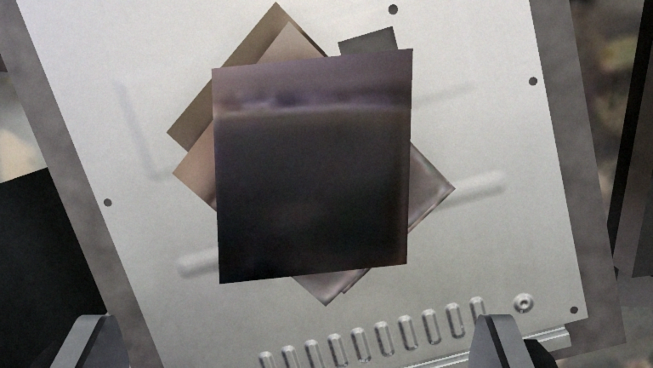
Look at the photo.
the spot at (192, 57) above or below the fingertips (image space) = above
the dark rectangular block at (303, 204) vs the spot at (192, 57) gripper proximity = the dark rectangular block at (303, 204)
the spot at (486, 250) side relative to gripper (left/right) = right
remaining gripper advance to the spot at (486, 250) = 12.1 cm
